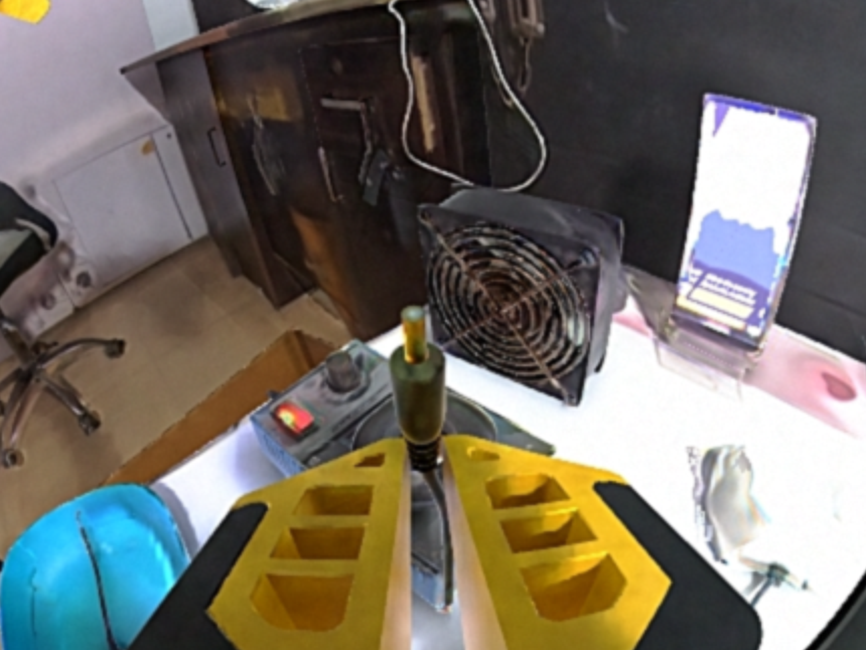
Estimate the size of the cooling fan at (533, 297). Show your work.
Actual span ≈ 12.3 cm
Opposite edges: (425, 277), (612, 312)
Span in pixels = √((612 - 425)² + (312 - 277)²) = 190 px
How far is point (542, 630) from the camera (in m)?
0.036
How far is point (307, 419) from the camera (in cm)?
25.6
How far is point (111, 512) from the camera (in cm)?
24.5
